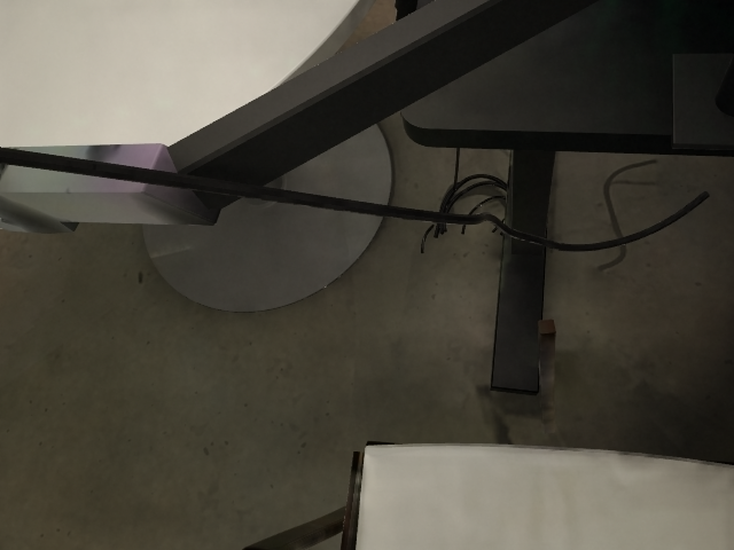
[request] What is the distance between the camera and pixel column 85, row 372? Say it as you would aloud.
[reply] four feet
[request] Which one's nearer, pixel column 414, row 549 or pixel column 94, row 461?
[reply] pixel column 414, row 549
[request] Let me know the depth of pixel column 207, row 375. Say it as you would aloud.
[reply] four feet
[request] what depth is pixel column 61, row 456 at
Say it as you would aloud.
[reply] four feet
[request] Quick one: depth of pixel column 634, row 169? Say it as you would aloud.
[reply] four feet
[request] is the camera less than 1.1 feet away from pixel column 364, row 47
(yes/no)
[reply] yes
